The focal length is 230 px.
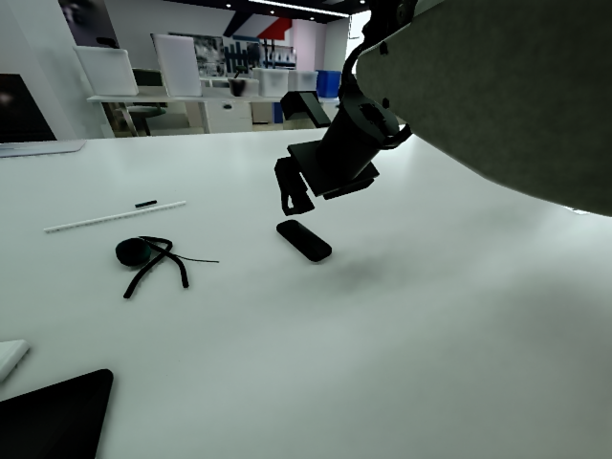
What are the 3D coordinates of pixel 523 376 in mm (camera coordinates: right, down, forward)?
(222, 150, 230)

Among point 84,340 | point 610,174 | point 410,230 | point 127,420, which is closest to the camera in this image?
point 610,174

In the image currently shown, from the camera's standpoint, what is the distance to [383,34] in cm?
14.9

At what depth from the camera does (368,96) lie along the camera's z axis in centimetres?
16.4

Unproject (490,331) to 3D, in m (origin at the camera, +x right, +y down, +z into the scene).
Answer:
(0.220, 0.122, 0.269)

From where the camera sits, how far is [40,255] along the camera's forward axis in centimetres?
33.3

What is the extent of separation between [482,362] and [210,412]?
273 mm

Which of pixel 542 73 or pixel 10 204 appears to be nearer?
pixel 542 73

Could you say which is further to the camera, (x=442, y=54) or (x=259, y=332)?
(x=259, y=332)

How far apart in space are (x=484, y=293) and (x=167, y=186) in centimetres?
64.9

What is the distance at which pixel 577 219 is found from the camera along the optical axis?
1.658ft

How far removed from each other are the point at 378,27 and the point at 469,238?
1.336ft

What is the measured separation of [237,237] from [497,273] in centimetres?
42.4

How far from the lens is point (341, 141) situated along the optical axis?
0.694 feet

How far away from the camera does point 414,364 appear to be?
0.766ft

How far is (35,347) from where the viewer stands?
0.229m

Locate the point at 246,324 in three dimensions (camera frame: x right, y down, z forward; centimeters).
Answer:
(-6.9, 11.0, 26.1)

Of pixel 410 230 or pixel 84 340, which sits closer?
pixel 84 340

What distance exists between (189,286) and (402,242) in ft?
1.140

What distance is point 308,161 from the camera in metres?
0.244

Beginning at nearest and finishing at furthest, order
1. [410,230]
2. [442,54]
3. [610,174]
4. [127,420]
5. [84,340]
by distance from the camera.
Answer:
[610,174]
[442,54]
[127,420]
[84,340]
[410,230]

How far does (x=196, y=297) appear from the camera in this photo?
0.941 ft

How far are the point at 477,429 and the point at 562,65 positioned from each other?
0.861 ft
